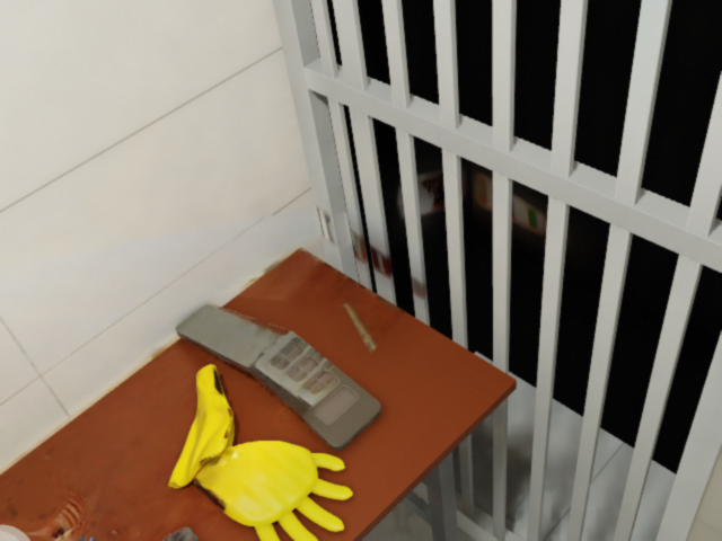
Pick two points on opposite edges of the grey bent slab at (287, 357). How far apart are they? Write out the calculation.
Physical span ≈ 10.0 cm
Edges: (266, 386), (301, 339)
Span in pixels = √((301 − 266)² + (386 − 339)²) = 59 px
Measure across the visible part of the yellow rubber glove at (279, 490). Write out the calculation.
Physical span ≈ 22.3 cm
Edges: (198, 490), (350, 490)
Span in pixels = 350 − 198 = 152 px
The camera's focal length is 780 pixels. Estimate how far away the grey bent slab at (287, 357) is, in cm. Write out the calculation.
Depth = focal length × physical span / span in pixels = 780 × 10.0 / 59 = 132.2 cm
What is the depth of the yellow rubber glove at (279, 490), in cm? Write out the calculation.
Depth = focal length × physical span / span in pixels = 780 × 22.3 / 152 = 114.4 cm
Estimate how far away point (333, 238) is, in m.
1.563
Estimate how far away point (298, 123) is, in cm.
140.0
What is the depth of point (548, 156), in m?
1.040
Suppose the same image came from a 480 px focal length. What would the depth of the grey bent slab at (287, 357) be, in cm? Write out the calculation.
Depth = focal length × physical span / span in pixels = 480 × 10.0 / 59 = 81.4 cm
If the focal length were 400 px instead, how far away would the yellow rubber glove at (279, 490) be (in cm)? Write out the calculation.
Depth = focal length × physical span / span in pixels = 400 × 22.3 / 152 = 58.7 cm
